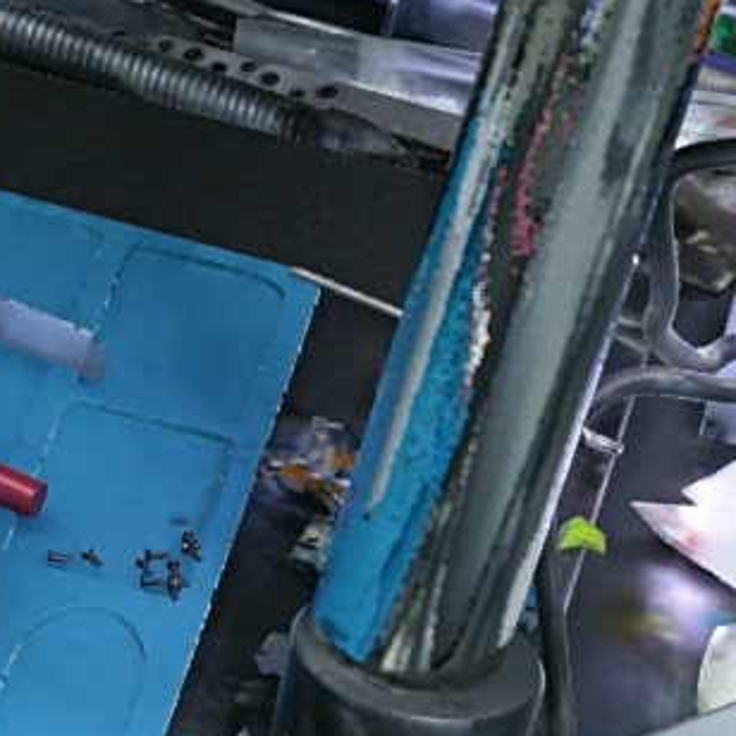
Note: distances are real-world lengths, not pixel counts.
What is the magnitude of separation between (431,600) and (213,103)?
0.27 metres

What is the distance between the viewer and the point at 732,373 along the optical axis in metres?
1.14

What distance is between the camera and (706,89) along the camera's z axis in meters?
1.24

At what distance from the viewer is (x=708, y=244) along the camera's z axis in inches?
47.62

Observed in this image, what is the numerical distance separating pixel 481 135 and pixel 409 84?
299 millimetres

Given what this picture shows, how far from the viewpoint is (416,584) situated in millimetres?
958

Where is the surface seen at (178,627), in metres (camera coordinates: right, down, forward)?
(-0.033, 0.044, 1.010)

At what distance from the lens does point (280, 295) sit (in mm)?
1123

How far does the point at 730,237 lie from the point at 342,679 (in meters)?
0.27

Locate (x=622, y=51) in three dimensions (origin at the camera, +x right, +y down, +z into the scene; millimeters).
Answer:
(39, -49, 910)

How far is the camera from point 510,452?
3.104ft

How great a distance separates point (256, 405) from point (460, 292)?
5.97 inches

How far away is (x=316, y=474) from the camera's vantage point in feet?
3.48

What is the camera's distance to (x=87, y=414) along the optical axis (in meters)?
1.07
